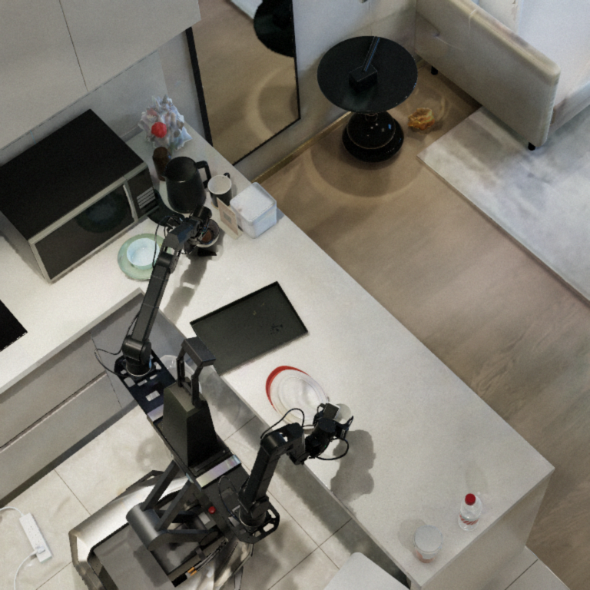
Question: Need depth of the microwave oven at 44,183 from the camera. Answer in centimeters.
Answer: approximately 406 cm

Question: Tell me if point 1,115 is farther away than the black tray at 259,322.
Answer: no

Question: distance camera the side table at 400,69
Answer in centimeters.
Answer: approximately 498 cm

Question: Depth check: is point 62,10 in front of the black appliance at 185,170 from the camera's point of view?
Answer: yes

Question: Give me the direct distance from the black appliance at 185,170 to point 62,10. Answer in centimeters.
Answer: approximately 96 cm

